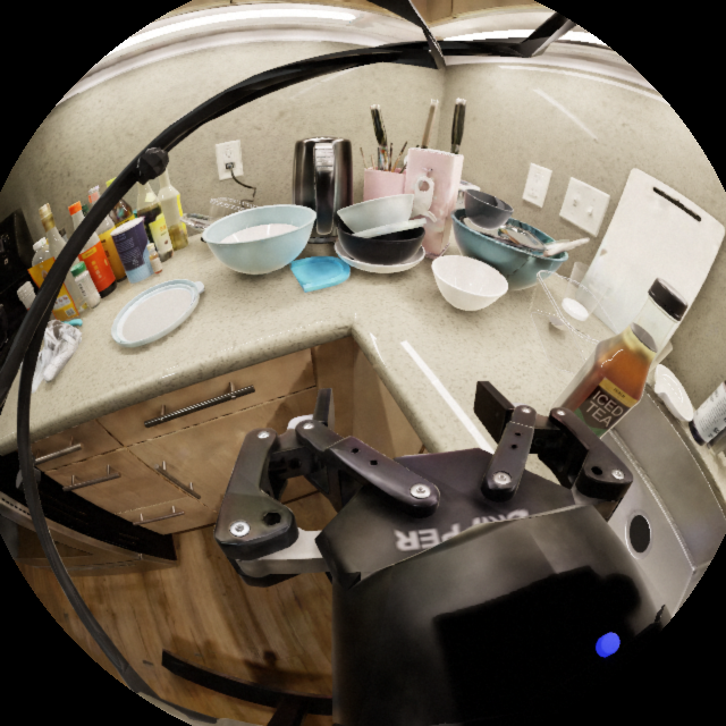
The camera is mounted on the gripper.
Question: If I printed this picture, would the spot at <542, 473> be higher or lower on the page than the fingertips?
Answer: lower

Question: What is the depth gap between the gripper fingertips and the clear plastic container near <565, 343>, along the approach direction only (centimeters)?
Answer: 13.5 centimeters

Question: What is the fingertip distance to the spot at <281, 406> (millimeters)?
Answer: 394 millimeters

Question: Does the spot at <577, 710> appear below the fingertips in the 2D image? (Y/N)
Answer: Y

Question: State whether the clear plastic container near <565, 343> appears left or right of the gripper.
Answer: right

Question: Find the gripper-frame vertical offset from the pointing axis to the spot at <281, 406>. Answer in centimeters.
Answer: down by 17.5 centimeters

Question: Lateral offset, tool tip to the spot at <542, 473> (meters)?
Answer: right by 0.173 meters

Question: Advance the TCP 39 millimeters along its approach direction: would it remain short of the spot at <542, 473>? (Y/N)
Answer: N

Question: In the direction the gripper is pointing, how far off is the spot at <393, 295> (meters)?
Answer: 0.304 meters

